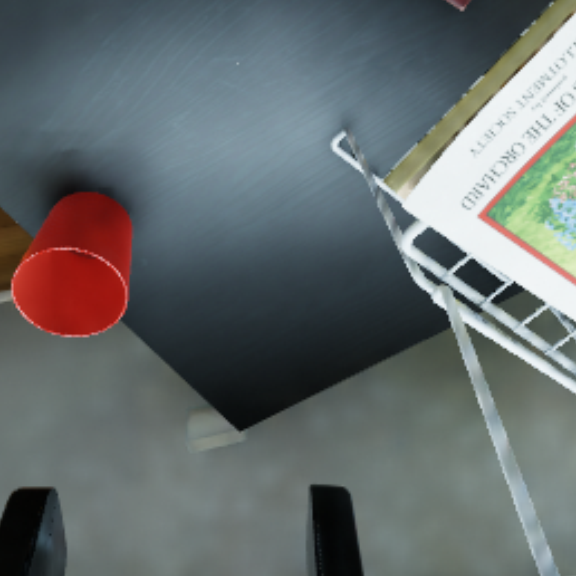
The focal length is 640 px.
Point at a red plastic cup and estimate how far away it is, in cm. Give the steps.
Position in the image: (90, 235)
Endpoints: (47, 331), (120, 203)
Size in pixels = √((120 − 47)² + (331 − 203)²) = 147 px
Physical size ≈ 10.5 cm
Distance from the camera = focal length × physical size / size in pixels = 640 × 10.5 / 147 = 45.7 cm
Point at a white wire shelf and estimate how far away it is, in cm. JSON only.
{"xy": [449, 304], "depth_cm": 27.8}
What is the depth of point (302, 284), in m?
0.538
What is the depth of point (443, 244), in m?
0.524
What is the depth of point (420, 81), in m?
0.450
